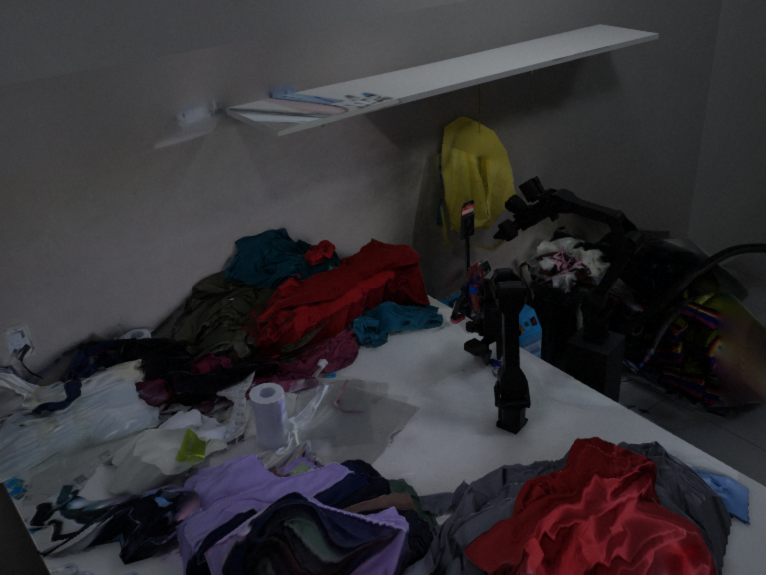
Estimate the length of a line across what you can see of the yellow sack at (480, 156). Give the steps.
Real span ~ 25.2 cm
Opposite edges: (440, 163), (506, 152)
Span in pixels = sqrt((506 - 440)**2 + (163 - 152)**2) = 67 px
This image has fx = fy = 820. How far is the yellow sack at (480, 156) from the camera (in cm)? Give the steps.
Depth = focal length * real span / span in pixels = 820 * 25.2 / 67 = 308.4 cm
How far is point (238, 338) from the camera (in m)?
2.528
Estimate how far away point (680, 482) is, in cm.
182.1
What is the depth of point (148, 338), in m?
2.525
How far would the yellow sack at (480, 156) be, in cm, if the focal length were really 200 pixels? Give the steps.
Depth = focal length * real span / span in pixels = 200 * 25.2 / 67 = 75.2 cm
